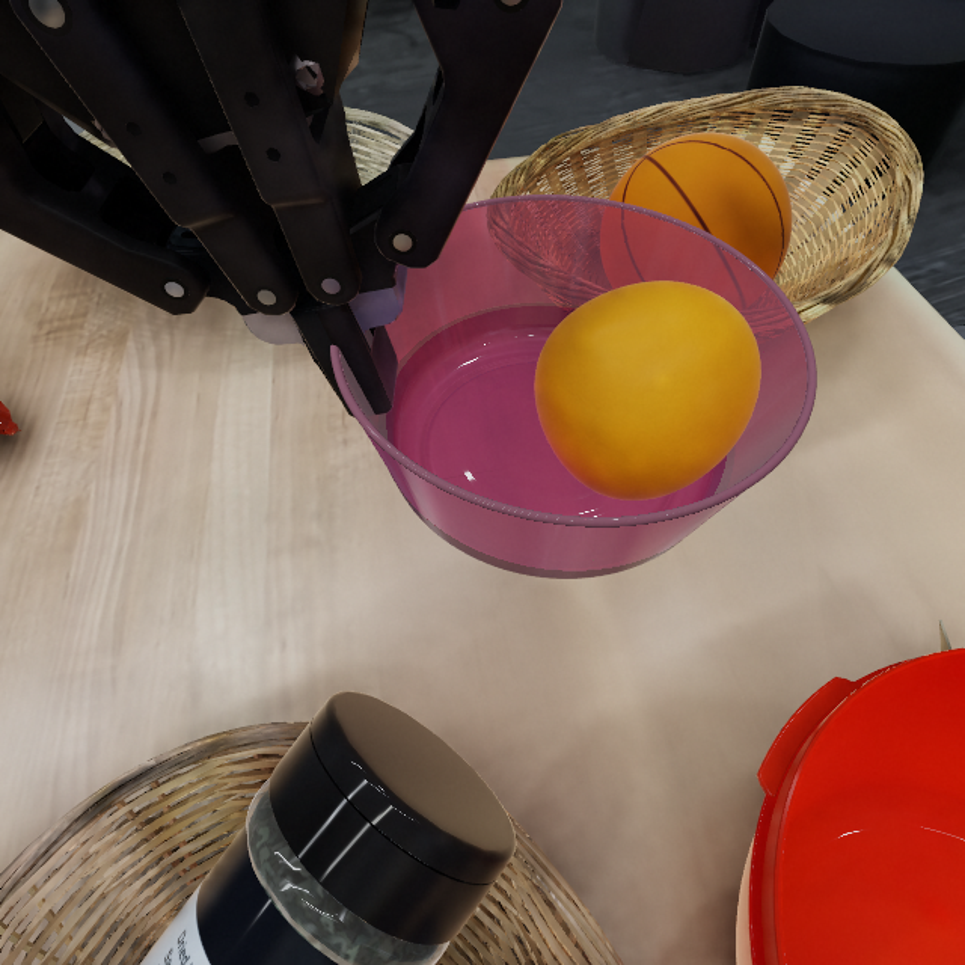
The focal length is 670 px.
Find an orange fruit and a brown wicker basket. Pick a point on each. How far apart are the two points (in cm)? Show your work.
Orange fruit: pixel (617, 407), depth ≈ 15.4 cm
Brown wicker basket: pixel (45, 849), depth ≈ 15.9 cm
Offset across the image ≈ 17.1 cm
Depth offset = 15.9 - 15.4 = 0.5 cm
Total distance = √(offset across the image² + depth offset²) = √(17.1² + 0.5²) = 17.1 cm
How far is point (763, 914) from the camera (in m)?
0.131
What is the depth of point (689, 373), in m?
0.150
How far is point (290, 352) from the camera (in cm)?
35.3
